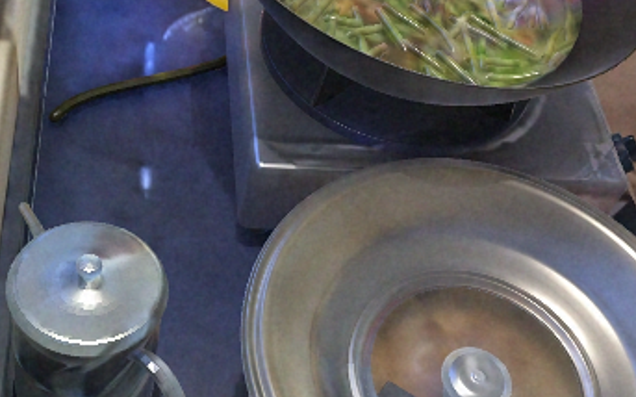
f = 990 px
Guess how far the silver steel wok lid at (542, 338) is from the lens. [inches]
Answer:
Somewhere near 28.8in.
Who's farther from the camera here, the small teapot at (41, 377) or the black wok at (614, 36)?
Answer:
Probably the black wok.
Is the surface at (525, 188) or is the surface at (143, 347) the farther one from the camera?
Answer:
The farther one is the surface at (525, 188).
Is it the surface at (245, 132) or the surface at (342, 357) that's farther from the camera?
Answer:
Looks like the surface at (245, 132).
So how far is the black wok at (614, 36) from the small teapot at (41, 377)? [inches]
Answer:
I'd say 20.2in.
